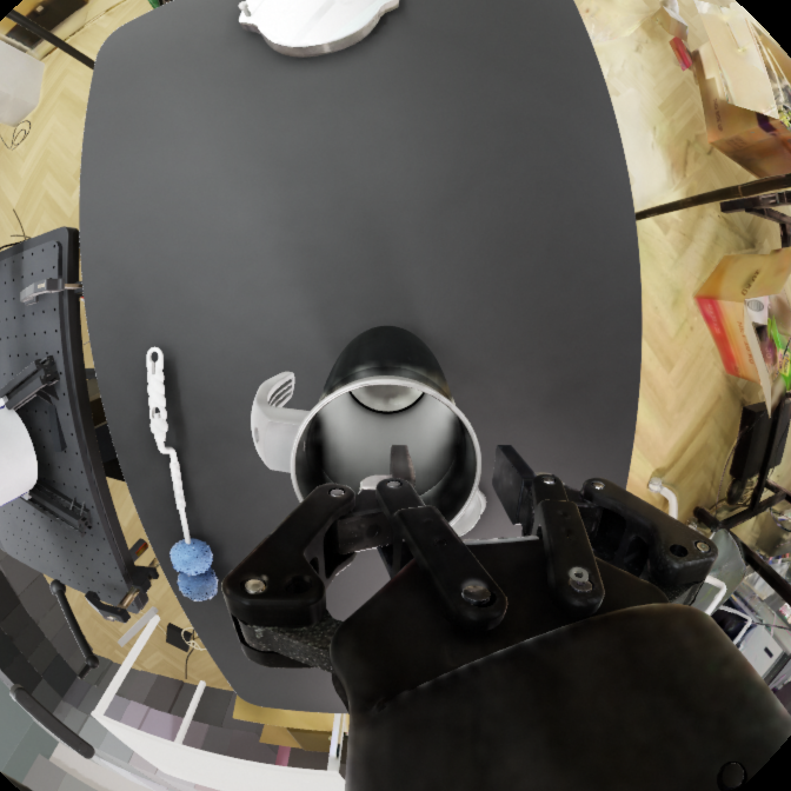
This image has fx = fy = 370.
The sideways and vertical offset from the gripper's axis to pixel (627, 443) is 28.2 cm right and 8.3 cm down.
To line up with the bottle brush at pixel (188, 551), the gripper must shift left.
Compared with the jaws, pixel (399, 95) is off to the left.
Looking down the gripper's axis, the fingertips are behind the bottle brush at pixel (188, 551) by 17.8 cm.
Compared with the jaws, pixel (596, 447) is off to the right.
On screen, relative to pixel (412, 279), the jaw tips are lower.
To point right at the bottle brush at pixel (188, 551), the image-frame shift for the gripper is down.
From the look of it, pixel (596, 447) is 39.2 cm from the camera.
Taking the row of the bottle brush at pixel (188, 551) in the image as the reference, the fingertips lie above it.
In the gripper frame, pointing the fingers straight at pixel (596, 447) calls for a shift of 23.1 cm right and 8.7 cm down.
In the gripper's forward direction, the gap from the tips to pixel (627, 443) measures 20.7 cm.
